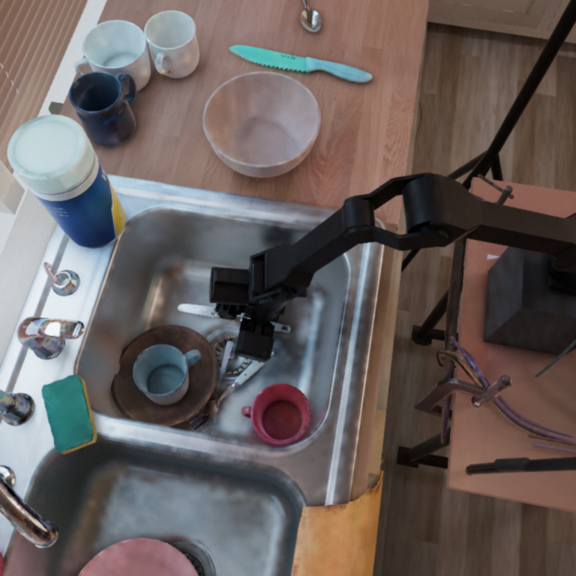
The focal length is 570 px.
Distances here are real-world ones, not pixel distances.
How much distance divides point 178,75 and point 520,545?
151.2 centimetres

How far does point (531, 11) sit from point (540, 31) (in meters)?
0.103

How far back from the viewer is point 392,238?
2.220 ft

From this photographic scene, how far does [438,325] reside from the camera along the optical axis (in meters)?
1.857

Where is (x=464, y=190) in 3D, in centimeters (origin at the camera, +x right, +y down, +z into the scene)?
(21.3, -11.7, 69.3)

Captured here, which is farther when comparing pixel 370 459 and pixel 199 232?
pixel 199 232

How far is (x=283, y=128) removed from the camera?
103.1 centimetres

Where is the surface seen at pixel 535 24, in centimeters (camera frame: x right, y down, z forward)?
(93.8, -100.1, 218.0)

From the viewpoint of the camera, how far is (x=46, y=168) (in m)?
0.755

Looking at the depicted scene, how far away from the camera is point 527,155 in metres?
2.103

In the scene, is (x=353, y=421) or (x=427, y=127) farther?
(x=427, y=127)

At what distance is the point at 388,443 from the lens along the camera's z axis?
1.716 meters

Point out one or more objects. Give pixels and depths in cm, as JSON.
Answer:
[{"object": "turquoise knife", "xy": [262, 58], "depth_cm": 109.7}, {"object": "bowl", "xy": [241, 133], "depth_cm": 102.8}, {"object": "dark blue mug", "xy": [114, 126], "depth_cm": 98.3}, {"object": "red cup", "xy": [292, 414], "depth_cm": 102.2}, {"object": "white mug", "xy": [108, 48], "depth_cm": 107.3}, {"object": "orange towel", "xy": [331, 528], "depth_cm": 77.2}]

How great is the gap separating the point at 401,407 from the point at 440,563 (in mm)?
438

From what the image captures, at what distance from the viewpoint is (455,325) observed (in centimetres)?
106.9

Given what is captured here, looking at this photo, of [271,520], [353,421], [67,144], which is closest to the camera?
[67,144]

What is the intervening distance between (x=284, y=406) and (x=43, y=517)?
418 mm

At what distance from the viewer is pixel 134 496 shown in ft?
3.217
